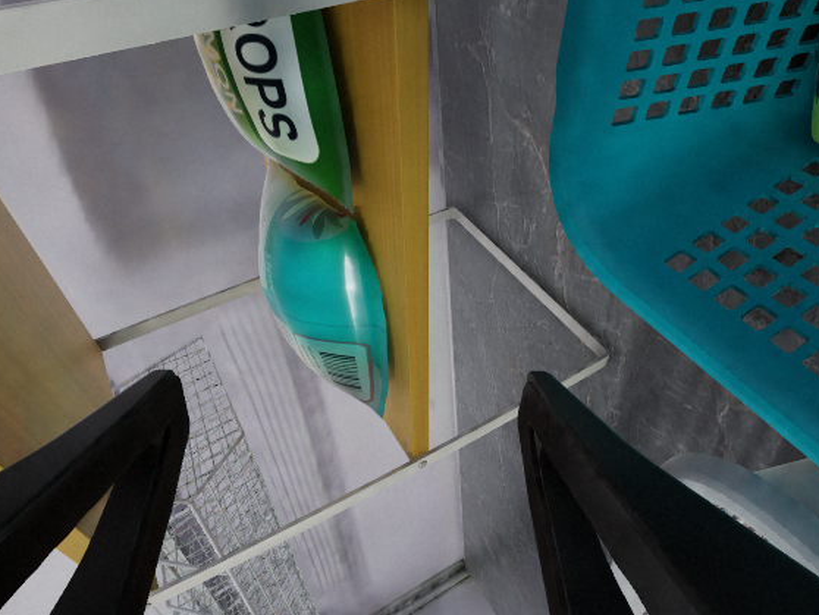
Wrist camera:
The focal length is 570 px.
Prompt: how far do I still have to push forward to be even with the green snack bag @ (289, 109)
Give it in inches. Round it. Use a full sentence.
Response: The approach-axis offset between the TCP and the green snack bag @ (289, 109) is 5 in.

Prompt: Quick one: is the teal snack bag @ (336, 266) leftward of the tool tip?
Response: Yes

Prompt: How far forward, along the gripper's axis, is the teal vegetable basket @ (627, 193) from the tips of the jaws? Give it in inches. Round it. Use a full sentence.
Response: The forward offset of the teal vegetable basket @ (627, 193) from the gripper's fingertips along the approach axis is 4 in.

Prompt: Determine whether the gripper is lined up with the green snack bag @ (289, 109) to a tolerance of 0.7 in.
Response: No

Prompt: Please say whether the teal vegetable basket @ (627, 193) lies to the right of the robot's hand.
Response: Yes

